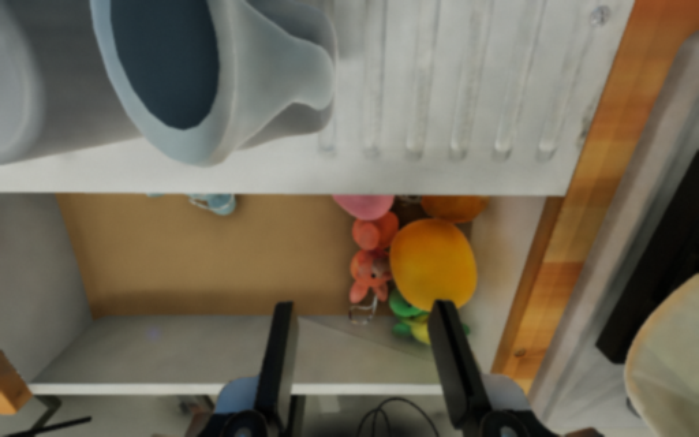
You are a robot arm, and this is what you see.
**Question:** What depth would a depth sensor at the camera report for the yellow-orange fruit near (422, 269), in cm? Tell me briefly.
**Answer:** It's roughly 18.8 cm from the lens.

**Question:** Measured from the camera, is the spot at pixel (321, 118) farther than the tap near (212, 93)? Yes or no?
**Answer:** Yes

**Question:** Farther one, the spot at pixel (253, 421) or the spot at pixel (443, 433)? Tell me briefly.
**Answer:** The spot at pixel (443, 433) is further away.

